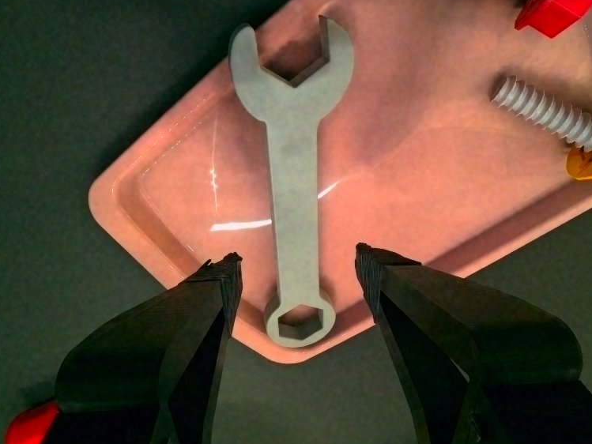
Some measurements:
[INFO] the toy wrench at 289,193 camera range: 15.9 cm
[INFO] farther target (the red toy screw at 537,9, the point at 226,194): The point at 226,194
[INFO] front-most of the point at 427,201, the point at 552,115: The point at 552,115
[INFO] depth of the point at 304,287: 19.1 cm
[INFO] the point at 163,209 depth value: 17.9 cm
[INFO] distance from camera to the point at 26,242: 18.7 cm
[INFO] the point at 458,238 camera depth: 19.9 cm
[INFO] Distance (the red toy screw at 537,9, the toy wrench at 289,193): 10.2 cm
